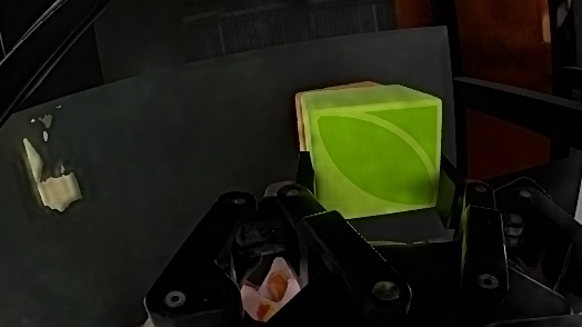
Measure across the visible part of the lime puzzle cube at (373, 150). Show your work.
Real size ≈ 5.5 cm
Edge pixels: (311, 157), (440, 144)
Size in pixels = √((440 − 311)² + (157 − 144)²) = 130 px
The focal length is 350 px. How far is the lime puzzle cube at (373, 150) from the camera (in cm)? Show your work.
Distance from the camera = focal length × real size / size in pixels = 350 × 5.5 / 130 = 14.8 cm
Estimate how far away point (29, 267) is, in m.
0.267
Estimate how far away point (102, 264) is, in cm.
27.4
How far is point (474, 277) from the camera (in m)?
0.075
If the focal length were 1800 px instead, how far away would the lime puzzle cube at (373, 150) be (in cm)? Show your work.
Distance from the camera = focal length × real size / size in pixels = 1800 × 5.5 / 130 = 76.2 cm
